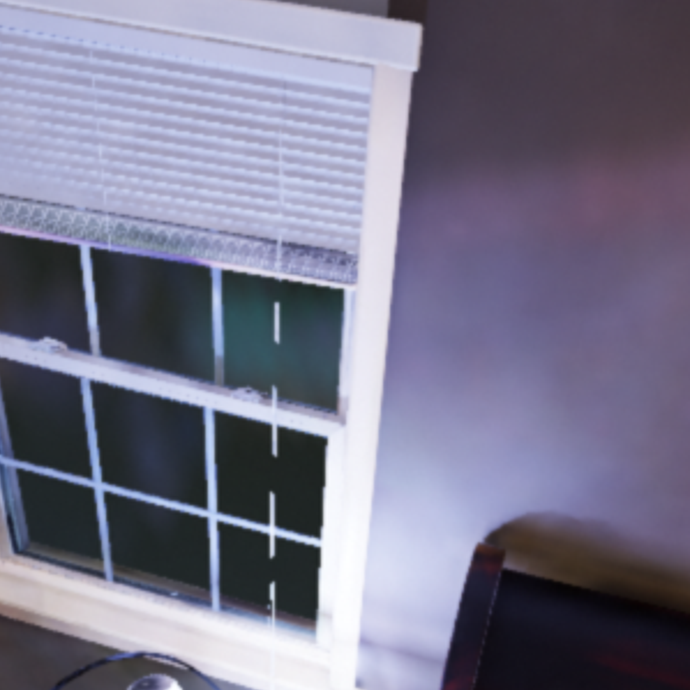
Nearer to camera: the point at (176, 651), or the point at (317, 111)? It's the point at (317, 111).
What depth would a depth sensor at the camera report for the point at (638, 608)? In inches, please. The depth is 42.9 inches.
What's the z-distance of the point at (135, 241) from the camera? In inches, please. Around 50.9 inches.
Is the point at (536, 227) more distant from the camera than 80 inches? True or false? False
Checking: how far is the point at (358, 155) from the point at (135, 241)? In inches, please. ~16.7 inches
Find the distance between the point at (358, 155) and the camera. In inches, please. Its depth is about 43.7 inches.
